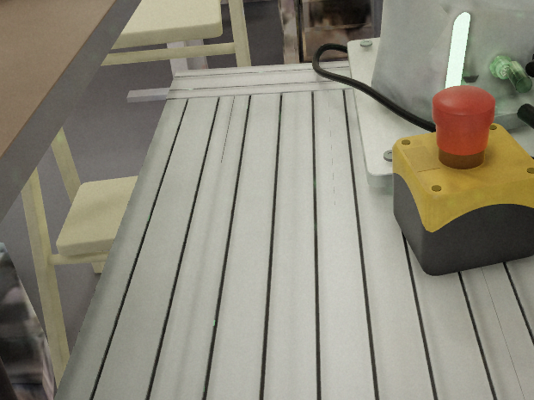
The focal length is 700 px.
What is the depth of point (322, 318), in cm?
40.9
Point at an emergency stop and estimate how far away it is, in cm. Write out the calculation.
Location: (481, 193)
Edge pixels: (447, 87), (484, 266)
Apparent span = √((484 - 447)² + (266 - 87)²) = 183 px
Actual span ≈ 11.4 cm
Depth = focal length · actual span / apparent span = 700 · 11.4 / 183 = 43.6 cm
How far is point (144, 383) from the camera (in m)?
0.37
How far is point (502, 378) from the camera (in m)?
0.37
